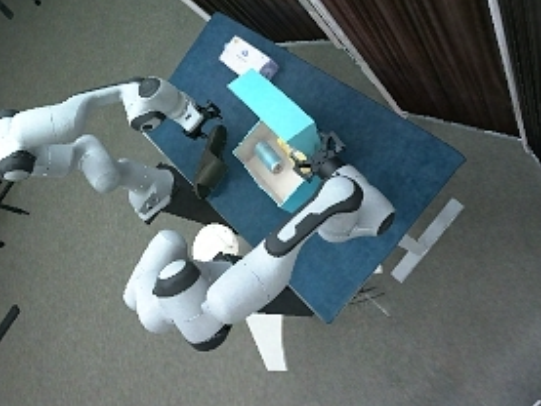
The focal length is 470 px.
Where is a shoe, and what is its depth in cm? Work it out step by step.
Pixel: (204, 178)
Opposite edges: (201, 198), (226, 131)
Size in the image = sqrt((226 - 201)**2 + (198 - 131)**2) = 72 px
Physical size ~ 27.6 cm
Distance from the camera = focal length * physical size / size in the image = 470 * 27.6 / 72 = 180.2 cm
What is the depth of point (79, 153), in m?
1.602
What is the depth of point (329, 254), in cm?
144.1
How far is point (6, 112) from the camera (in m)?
1.377
